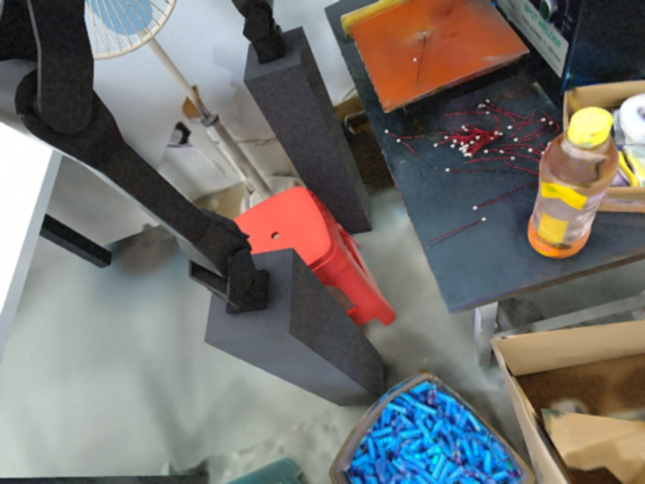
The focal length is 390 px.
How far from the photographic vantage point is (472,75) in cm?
53.5

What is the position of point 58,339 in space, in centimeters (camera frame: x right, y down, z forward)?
(-114.6, 42.3, 171.4)

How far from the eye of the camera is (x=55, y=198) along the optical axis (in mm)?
1610

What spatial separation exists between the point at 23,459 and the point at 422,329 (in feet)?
5.09

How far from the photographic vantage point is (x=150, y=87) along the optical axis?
50.42 inches

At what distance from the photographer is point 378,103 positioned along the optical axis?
72.2 centimetres

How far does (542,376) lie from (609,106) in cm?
63.4

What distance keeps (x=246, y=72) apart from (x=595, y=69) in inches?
26.94

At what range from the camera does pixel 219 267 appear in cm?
49.0

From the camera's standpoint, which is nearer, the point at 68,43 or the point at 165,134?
the point at 68,43

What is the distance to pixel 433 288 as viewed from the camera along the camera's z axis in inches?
50.60

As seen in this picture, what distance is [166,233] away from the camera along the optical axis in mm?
1816

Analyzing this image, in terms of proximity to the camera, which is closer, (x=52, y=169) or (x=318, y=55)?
(x=52, y=169)

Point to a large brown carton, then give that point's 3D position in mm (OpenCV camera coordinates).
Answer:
(605, 341), at (522, 183, 727)

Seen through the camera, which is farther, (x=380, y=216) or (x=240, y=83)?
(x=380, y=216)

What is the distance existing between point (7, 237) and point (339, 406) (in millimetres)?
974

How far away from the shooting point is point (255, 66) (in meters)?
0.91

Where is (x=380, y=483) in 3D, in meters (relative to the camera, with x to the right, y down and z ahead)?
(0.133, 0.554, 0.904)

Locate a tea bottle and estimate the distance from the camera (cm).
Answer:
[586,177], 35.2 cm
